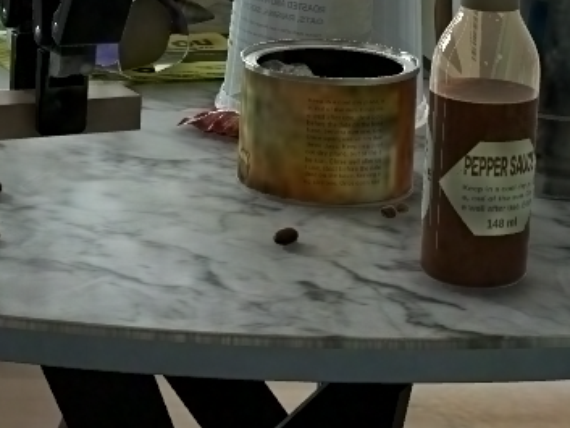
I'm curious how wide the open cylindrical container at pixel (x=349, y=149) is. Reply in plain English.
Answer: It measures about 8.2 cm.
In this picture, how far from the camera is the open cylindrical container at pixel (x=349, y=149)? Reply in plain English.
Answer: Depth: 116.7 cm.
The sauce bottle at pixel (x=473, y=115) to the open cylindrical container at pixel (x=349, y=149), how far? Reply in plain English.
Answer: Roughly 13.3 cm.
Please tell me the depth of the wooden block at pixel (x=20, y=109) as seen from the camera. Reply in plain English.
Answer: 105.1 cm, roughly.
Estimate how far from the lens the sauce bottle at pixel (x=473, y=115) is. Reply in plain English.
Answer: Depth: 104.7 cm.
